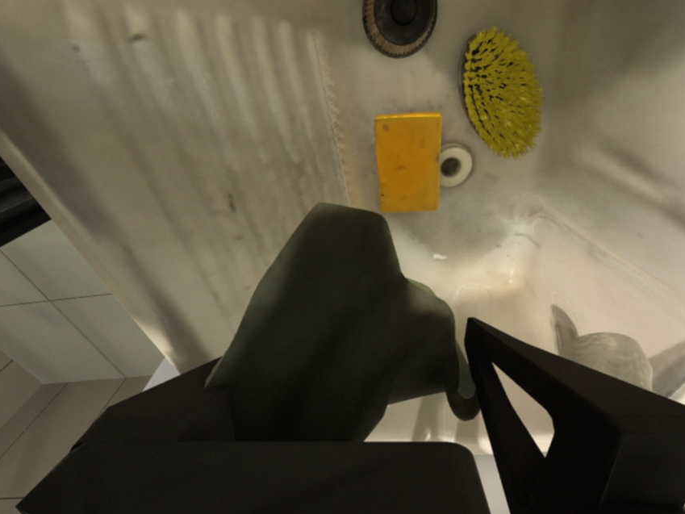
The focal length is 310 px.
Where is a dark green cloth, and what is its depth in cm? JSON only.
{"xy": [321, 355], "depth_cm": 8.7}
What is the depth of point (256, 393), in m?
0.07
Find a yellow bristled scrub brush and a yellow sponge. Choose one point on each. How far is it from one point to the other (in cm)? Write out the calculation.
Yellow bristled scrub brush: pixel (497, 82), depth: about 30.4 cm
Yellow sponge: pixel (412, 135), depth: about 33.4 cm
Difference in the image plane: about 8.8 cm
Depth difference = 33.4 - 30.4 = 3.0 cm
Straight-line distance = sqrt(difference in the image plane^2 + depth difference^2) = sqrt(8.8^2 + 3.0^2) = 9.3 cm
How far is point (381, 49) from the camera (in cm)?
31.0
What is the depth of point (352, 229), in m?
0.09
